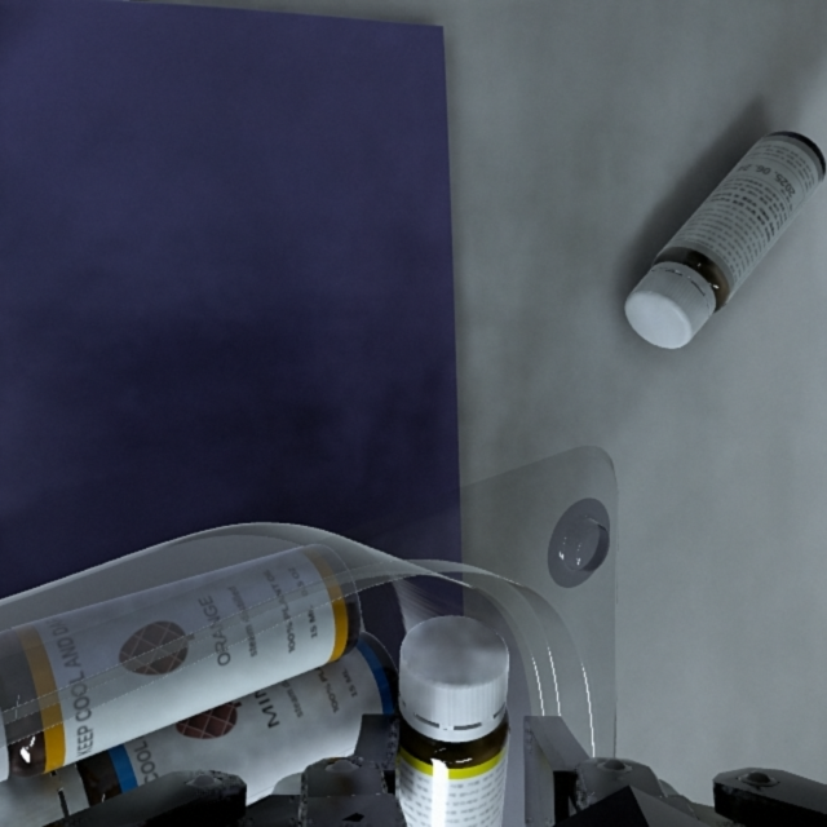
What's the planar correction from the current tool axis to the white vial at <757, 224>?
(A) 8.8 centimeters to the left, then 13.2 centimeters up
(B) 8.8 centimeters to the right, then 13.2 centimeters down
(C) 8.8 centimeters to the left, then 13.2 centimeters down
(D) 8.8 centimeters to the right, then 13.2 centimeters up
(D) 8.8 centimeters to the right, then 13.2 centimeters up
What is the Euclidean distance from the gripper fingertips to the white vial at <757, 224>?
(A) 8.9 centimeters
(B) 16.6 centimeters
(B) 16.6 centimeters
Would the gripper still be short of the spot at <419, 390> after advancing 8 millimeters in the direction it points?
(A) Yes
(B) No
(A) Yes
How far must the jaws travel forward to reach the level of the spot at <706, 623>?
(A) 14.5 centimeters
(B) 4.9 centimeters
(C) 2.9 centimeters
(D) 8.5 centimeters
(A) 14.5 centimeters
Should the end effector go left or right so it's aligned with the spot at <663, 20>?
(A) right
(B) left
(A) right
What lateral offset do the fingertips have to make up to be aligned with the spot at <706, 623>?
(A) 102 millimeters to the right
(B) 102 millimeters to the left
(A) 102 millimeters to the right
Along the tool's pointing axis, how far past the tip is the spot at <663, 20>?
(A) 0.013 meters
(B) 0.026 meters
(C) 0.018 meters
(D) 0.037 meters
(D) 0.037 meters
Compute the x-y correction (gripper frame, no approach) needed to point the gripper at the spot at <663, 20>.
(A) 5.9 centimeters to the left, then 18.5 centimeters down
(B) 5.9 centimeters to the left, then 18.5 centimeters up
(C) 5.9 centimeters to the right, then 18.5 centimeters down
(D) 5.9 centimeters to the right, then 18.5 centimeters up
(D) 5.9 centimeters to the right, then 18.5 centimeters up
